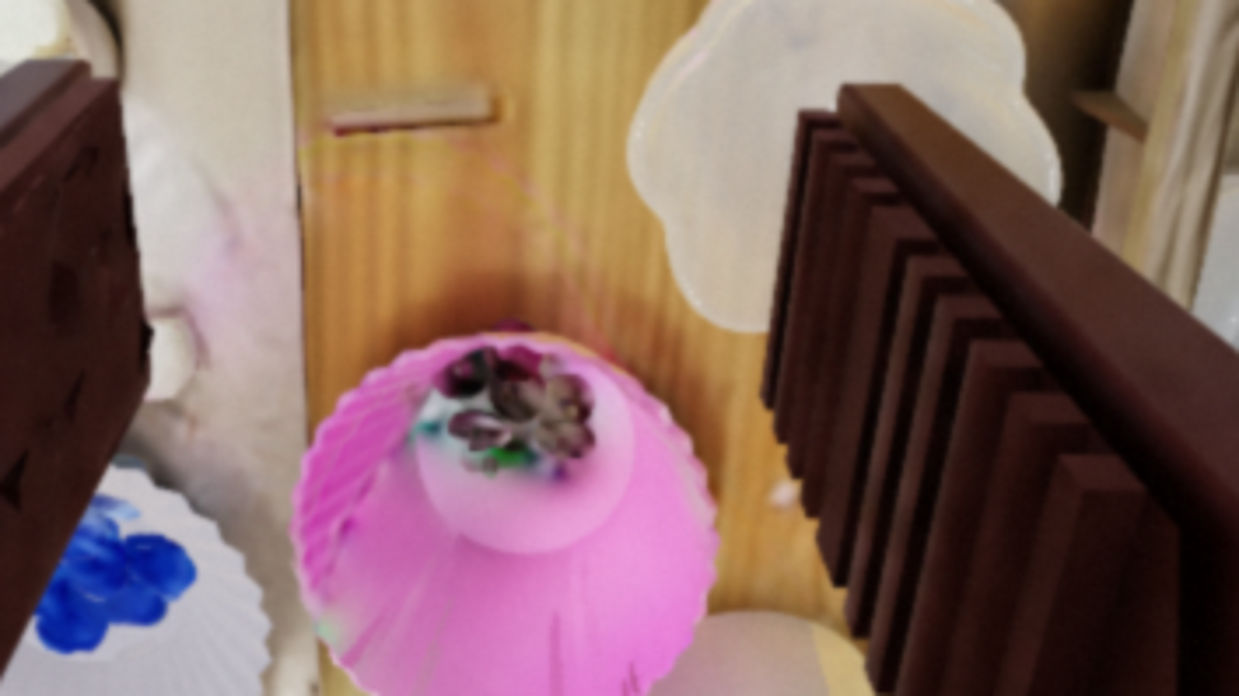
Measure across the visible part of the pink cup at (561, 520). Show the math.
Physical size: about 7.5 cm
Edges: (301, 592), (706, 481)
Apparent size = sqrt((706 - 301)^2 + (592 - 481)^2) = 420 px
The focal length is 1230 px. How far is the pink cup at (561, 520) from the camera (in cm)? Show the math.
Distance = focal length * physical size / apparent size = 1230 * 7.5 / 420 = 22.0 cm
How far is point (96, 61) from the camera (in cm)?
20.4
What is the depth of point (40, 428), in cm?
6.1
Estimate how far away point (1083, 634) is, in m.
0.04
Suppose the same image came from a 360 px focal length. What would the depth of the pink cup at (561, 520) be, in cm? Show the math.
Distance = focal length * physical size / apparent size = 360 * 7.5 / 420 = 6.4 cm
